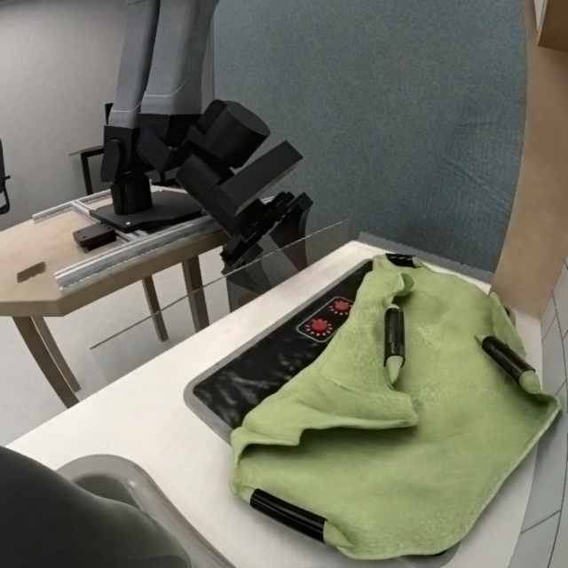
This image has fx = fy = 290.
Compared with the surface at (408, 15), is the surface at (557, 308) closer to the camera?
Answer: yes
Is the green cloth at (394, 479) farther from the camera than the surface at (234, 184)?
Answer: no
Work out whether the surface at (189, 62) or the surface at (90, 201) is the more distant one. Reply in plain English.
Answer: In this photo, of the surface at (189, 62) and the surface at (90, 201), the more distant one is the surface at (90, 201).
Which has the larger distance to the camera, the surface at (254, 493) or the surface at (439, 227)? Reply in plain English.
Answer: Ranking the surface at (254, 493) and the surface at (439, 227) by depth, the farther comes out as the surface at (439, 227).
Say how far the green cloth at (394, 479) is from the surface at (90, 201). Round it. Reply in plain English.
Answer: The 3D distance between the green cloth at (394, 479) and the surface at (90, 201) comes to 0.79 m.
